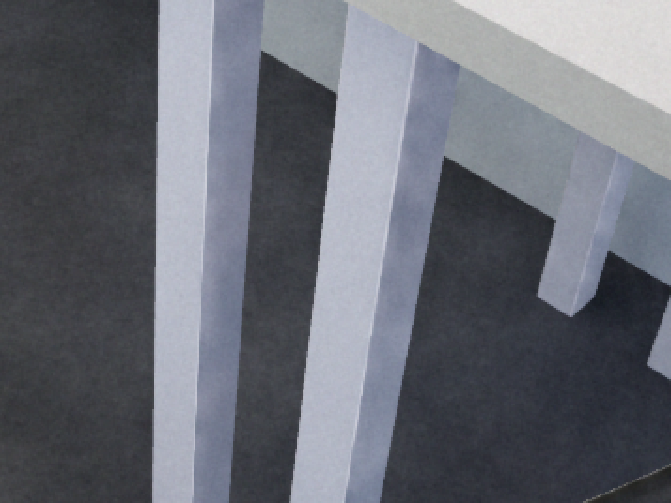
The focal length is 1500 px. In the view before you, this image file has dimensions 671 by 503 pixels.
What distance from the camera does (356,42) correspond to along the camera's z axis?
688 mm

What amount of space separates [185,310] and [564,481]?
544mm

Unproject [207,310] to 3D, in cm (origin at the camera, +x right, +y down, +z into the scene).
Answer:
(-7.7, 3.6, 90.5)

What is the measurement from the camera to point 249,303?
1.457 m

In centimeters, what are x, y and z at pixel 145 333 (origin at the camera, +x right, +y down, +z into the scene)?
(-17.9, 7.8, 141.7)

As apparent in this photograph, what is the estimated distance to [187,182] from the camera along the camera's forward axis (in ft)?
2.751

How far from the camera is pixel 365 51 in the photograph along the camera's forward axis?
0.687 m

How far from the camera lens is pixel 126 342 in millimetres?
1406

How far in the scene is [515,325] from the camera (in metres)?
1.471

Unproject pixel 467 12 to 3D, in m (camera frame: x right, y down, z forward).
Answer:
(0.046, -0.086, 0.546)

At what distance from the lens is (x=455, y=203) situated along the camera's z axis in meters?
1.584

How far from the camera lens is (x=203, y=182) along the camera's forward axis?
82.8cm

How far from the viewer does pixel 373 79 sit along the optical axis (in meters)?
0.694
